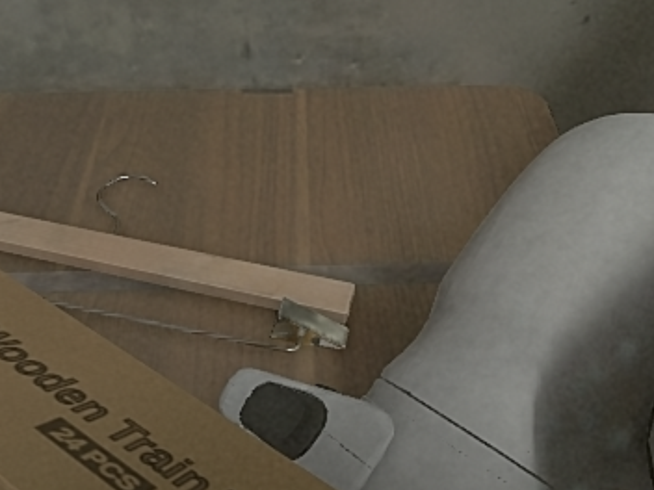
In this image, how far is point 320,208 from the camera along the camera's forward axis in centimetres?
49.9

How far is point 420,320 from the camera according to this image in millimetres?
430

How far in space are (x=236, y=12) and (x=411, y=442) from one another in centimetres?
44.5

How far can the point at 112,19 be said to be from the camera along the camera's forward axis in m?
0.551

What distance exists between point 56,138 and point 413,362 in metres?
0.436

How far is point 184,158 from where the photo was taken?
53.5 cm

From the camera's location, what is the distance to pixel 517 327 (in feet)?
0.676

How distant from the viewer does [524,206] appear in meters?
0.227

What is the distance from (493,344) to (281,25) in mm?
425

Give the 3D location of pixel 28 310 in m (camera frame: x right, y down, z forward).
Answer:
(-0.092, 0.021, 0.193)

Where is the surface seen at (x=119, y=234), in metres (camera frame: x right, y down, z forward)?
(-0.154, -0.006, 0.474)

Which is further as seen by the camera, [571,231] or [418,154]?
[418,154]

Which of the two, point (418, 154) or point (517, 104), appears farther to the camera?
point (517, 104)

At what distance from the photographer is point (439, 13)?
56.6 centimetres

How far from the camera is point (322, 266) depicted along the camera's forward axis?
45.9 cm

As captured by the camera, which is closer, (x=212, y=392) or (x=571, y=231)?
(x=571, y=231)

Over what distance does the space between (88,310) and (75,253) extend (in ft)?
0.163

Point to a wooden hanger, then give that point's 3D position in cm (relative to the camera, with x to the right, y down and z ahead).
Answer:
[257, 284], at (-4.7, 2.8, 42.6)
